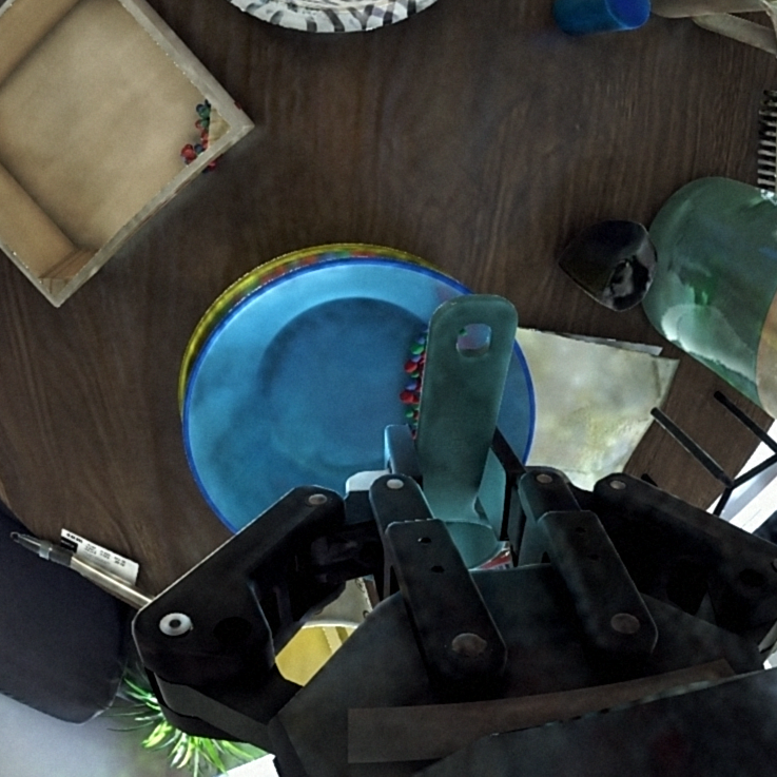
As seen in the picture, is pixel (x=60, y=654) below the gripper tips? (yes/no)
Yes.
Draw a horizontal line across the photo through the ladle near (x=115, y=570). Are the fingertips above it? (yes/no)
Yes.
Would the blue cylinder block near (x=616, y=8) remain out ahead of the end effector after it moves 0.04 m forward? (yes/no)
Yes.
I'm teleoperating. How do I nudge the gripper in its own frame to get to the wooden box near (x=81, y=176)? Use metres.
Left: 0.182 m; up: 0.102 m; forward: 0.135 m.
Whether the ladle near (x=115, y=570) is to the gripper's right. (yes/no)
No.
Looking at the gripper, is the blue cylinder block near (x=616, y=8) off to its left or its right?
Right.
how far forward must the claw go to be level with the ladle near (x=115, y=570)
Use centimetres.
18.4 cm.
